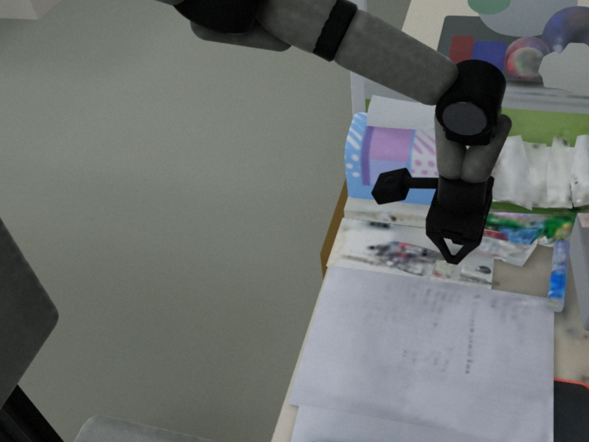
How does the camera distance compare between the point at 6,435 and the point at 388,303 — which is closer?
the point at 388,303

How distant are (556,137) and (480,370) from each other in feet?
1.155

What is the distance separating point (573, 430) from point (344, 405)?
0.829 feet

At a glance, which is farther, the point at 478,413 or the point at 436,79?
the point at 478,413

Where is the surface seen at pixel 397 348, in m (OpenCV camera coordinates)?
(0.129, 0.160, 0.772)

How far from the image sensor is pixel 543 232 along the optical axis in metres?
0.859

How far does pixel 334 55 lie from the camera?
64.0cm

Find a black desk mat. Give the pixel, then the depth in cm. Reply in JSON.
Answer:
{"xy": [579, 416], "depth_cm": 68.7}

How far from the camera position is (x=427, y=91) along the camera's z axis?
2.081ft

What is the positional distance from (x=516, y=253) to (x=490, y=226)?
0.060 m

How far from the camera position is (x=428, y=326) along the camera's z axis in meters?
0.791

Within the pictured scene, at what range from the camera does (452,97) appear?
2.054 ft

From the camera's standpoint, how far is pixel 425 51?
0.628 metres

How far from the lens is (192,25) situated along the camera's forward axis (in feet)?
2.069

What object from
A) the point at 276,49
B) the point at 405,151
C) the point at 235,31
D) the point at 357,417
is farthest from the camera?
the point at 405,151

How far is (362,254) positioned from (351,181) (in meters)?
0.113

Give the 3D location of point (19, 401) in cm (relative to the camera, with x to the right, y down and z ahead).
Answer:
(-38.6, 25.3, 87.4)

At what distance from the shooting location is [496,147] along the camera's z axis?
0.695 m
